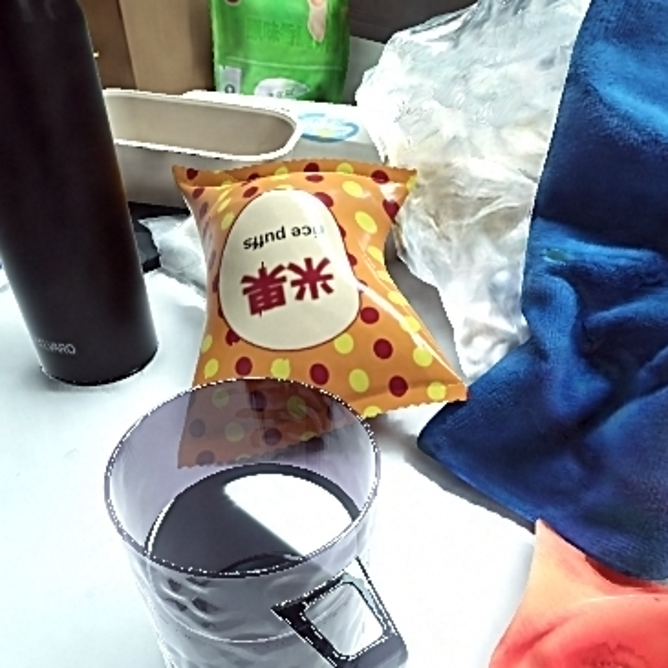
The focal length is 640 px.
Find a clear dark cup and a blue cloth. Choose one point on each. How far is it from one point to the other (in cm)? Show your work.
Clear dark cup: pixel (280, 544), depth ≈ 21.2 cm
Blue cloth: pixel (634, 334), depth ≈ 28.9 cm
Difference across the image ≈ 16.6 cm
Depth difference = 28.9 − 21.2 = 7.7 cm
Distance = √(difference across the image² + depth difference²) = √(16.6² + 7.7²) = 18.3 cm
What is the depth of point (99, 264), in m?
0.314
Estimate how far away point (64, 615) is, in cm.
25.4
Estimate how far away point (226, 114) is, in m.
0.515
